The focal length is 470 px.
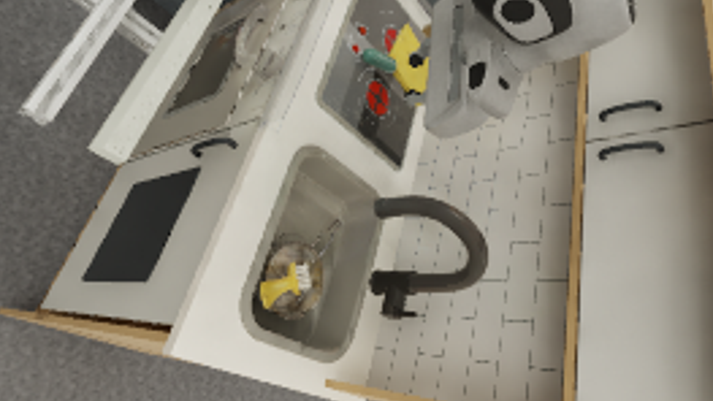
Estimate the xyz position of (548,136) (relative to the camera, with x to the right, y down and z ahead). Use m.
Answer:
(0.273, -0.090, 0.624)

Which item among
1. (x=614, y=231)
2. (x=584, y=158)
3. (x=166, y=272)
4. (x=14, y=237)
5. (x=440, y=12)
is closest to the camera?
(x=614, y=231)

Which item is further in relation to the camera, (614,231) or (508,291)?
(508,291)

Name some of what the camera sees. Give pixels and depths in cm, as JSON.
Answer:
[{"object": "yellow brush", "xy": [294, 272], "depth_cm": 60.7}]

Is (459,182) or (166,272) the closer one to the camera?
(166,272)

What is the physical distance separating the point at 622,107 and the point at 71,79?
1.743ft

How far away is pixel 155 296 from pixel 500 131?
19.93 inches

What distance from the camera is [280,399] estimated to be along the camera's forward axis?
131.5cm

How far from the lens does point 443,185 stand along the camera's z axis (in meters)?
0.713

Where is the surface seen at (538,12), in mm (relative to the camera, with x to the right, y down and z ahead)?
(174, -177, 415)

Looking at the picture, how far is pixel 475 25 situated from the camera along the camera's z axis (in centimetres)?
52.1

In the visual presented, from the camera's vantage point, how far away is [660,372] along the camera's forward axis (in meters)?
0.370

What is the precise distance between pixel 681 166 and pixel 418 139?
41.9 centimetres

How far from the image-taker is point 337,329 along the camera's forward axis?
0.634m

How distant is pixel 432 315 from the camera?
61.9cm

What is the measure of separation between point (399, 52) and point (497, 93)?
274mm

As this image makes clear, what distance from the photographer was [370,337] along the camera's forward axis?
0.653m

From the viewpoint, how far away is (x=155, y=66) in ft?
1.531
